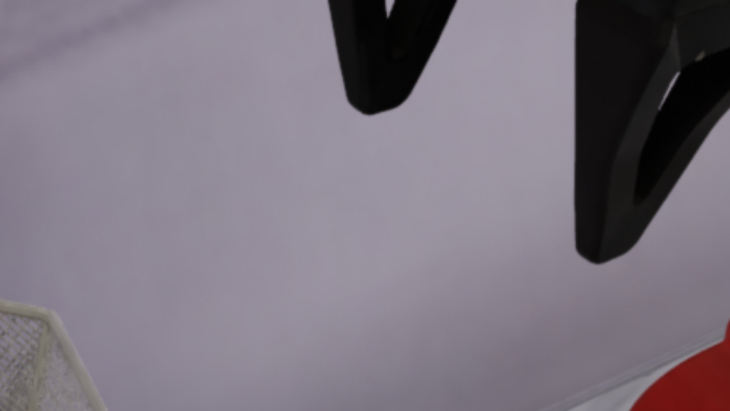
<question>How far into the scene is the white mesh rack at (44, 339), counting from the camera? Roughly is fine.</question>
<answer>88 cm</answer>
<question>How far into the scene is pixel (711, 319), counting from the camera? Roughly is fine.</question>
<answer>113 cm</answer>
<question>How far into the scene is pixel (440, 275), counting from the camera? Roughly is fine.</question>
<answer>110 cm</answer>
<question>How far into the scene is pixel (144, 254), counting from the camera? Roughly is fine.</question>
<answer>106 cm</answer>
